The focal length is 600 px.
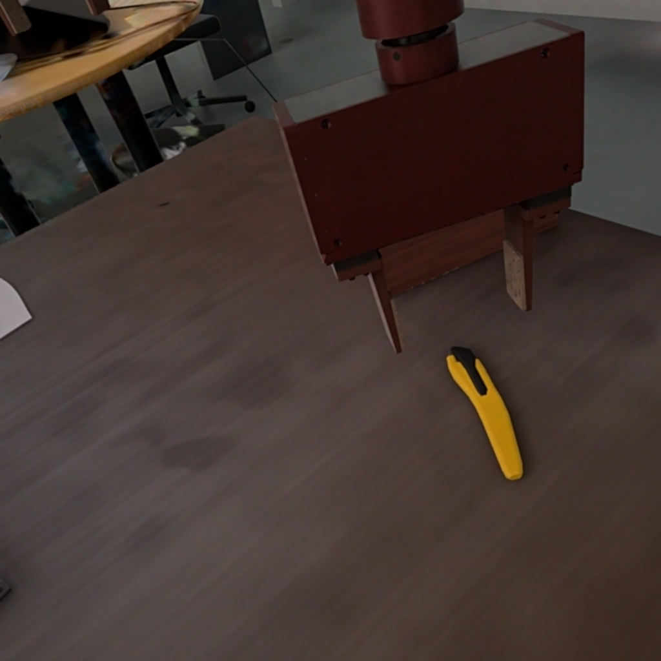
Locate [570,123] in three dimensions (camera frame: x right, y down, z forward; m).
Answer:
(0.116, -0.100, 0.293)

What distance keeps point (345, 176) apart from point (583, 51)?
0.121 meters

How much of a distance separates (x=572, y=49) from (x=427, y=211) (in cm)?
9.5

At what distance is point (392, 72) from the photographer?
0.274 m

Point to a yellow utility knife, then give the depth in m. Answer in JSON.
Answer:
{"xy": [474, 379], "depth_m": 0.371}

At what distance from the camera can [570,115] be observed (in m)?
0.291

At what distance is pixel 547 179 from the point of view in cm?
30.8

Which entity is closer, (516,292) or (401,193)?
(401,193)

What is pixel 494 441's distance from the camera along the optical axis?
0.336 metres

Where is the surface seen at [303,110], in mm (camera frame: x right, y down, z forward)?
(-13, -101, 279)

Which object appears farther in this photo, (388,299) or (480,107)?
(388,299)

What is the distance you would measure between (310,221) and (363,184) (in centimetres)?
3.1

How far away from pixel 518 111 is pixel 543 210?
5.9cm

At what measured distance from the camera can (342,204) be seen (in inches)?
11.54

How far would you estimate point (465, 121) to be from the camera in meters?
0.282

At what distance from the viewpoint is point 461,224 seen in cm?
44.5

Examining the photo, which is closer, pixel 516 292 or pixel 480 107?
pixel 480 107

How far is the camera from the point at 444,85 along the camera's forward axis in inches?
10.64
